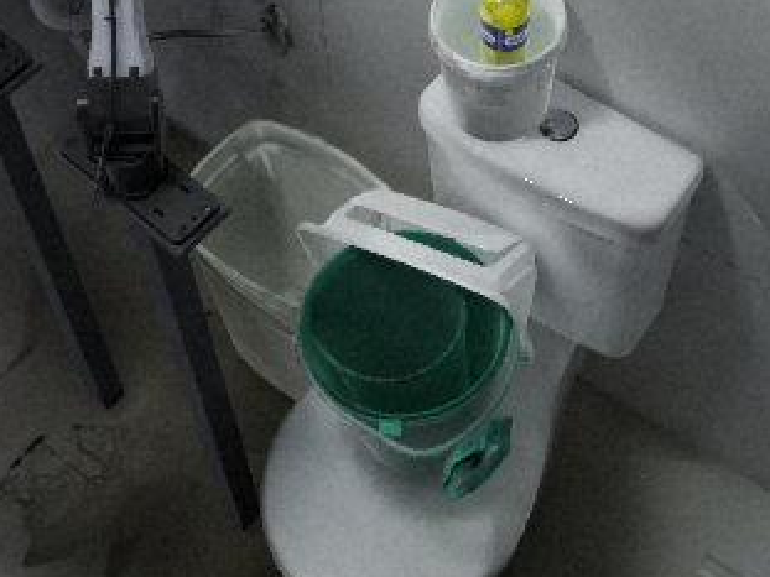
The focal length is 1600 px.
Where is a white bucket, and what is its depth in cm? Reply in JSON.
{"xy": [476, 100], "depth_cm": 194.7}
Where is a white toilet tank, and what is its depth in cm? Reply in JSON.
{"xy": [585, 276], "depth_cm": 208.0}
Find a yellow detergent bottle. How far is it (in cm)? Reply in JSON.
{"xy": [501, 3], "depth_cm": 187.6}
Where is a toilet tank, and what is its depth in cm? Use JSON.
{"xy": [585, 154], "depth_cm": 200.0}
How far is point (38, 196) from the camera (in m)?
2.20
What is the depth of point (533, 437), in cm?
215.6
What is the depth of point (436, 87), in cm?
208.2
